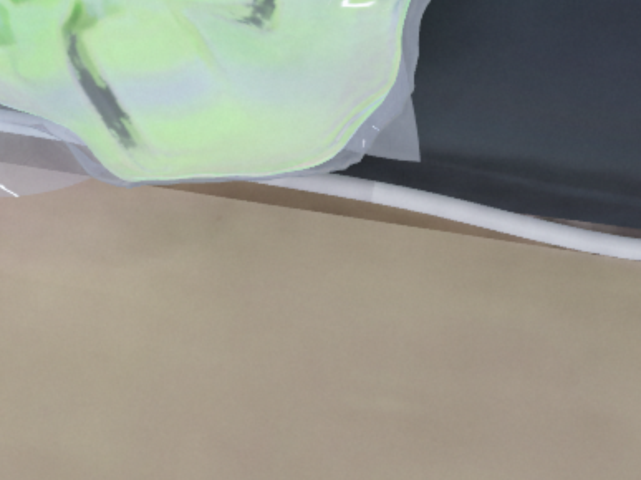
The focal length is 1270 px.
Query: the depth at the spot at pixel column 229, row 351? (Unit: centimeters) No need to be exact. Format: JSON
Result: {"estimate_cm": 35}
Query: Depth reading at the white cable at column 433, row 207? (Unit: centimeters) No need to be exact. Format: JSON
Result: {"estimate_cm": 34}
Query: Find the distance between the spot at pixel column 403, row 229 and the camera. (Unit: centimeters) No need to be exact. Format: JSON
Result: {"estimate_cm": 38}
